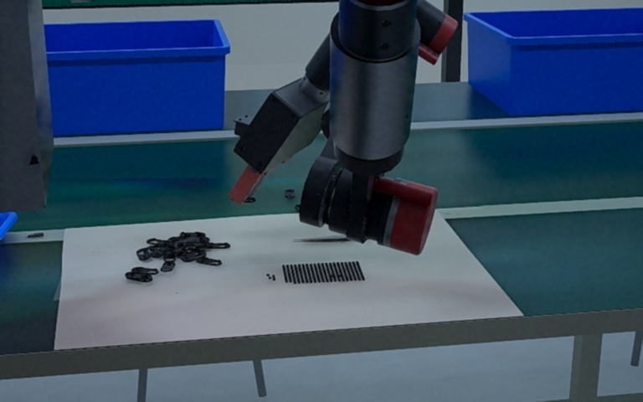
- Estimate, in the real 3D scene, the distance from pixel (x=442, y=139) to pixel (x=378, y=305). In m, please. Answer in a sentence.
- As the crow flies, pixel (x=442, y=139) to pixel (x=378, y=305) is 0.68 m.
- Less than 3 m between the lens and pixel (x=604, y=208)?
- yes
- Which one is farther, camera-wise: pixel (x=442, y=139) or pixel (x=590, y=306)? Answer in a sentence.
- Seen from the camera, of pixel (x=442, y=139) and pixel (x=590, y=306) the further one is pixel (x=442, y=139).
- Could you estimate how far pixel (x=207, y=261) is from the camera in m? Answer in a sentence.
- Judging by eye, pixel (x=207, y=261) is 1.21 m from the camera.
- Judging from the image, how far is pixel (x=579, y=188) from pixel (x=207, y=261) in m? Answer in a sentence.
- The vector from pixel (x=579, y=188) to pixel (x=207, y=261) has a length of 0.58 m.
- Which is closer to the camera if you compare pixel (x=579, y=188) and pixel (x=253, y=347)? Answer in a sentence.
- In the comparison between pixel (x=579, y=188) and pixel (x=253, y=347), the closer to the camera is pixel (x=253, y=347).
